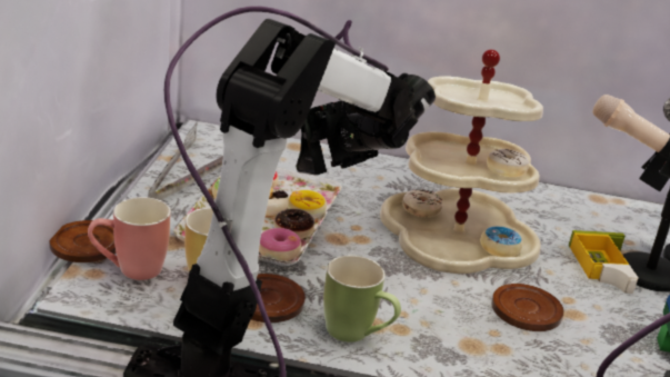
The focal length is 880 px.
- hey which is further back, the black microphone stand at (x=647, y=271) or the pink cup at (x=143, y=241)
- Seen from the camera, of the black microphone stand at (x=647, y=271) and the pink cup at (x=143, y=241) the further one is the black microphone stand.
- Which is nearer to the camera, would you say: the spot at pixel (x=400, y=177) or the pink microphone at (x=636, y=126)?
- Between the spot at pixel (x=400, y=177) and the pink microphone at (x=636, y=126), the one that comes first in depth is the pink microphone at (x=636, y=126).
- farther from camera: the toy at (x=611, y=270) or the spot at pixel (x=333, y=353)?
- Given the toy at (x=611, y=270) and the spot at pixel (x=333, y=353), the farther one from the lens is the toy at (x=611, y=270).
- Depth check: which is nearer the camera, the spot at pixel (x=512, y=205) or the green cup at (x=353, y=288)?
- Comparing how far the spot at pixel (x=512, y=205) and the green cup at (x=353, y=288) are from the camera, the nearer is the green cup at (x=353, y=288).
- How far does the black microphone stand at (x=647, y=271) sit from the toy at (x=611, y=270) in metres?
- The Euclidean distance from the toy at (x=611, y=270) to the black microphone stand at (x=647, y=271) measures 0.08 meters.
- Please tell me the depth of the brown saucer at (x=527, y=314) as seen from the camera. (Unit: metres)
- The distance between the camera and the brown saucer at (x=527, y=314) comes out to 1.34 meters.
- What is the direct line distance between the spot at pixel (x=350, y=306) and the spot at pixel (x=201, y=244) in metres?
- The real-world distance between the spot at pixel (x=350, y=306) and the spot at pixel (x=201, y=244) is approximately 0.24 meters.
